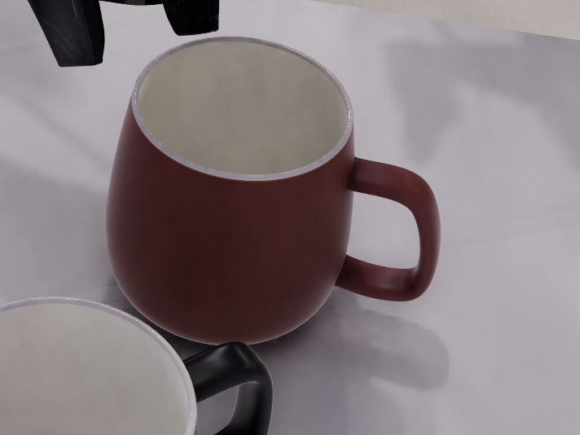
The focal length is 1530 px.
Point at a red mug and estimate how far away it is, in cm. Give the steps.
Pixel: (192, 248)
Endpoints: (218, 36), (299, 325)
Size in the image = sqrt((299 - 218)^2 + (325 - 36)^2) = 300 px
Real size ≈ 11.1 cm
Distance = focal length * real size / size in the image = 1530 * 11.1 / 300 = 56.6 cm
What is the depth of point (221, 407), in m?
0.554
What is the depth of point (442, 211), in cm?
63.5
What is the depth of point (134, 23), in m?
0.714
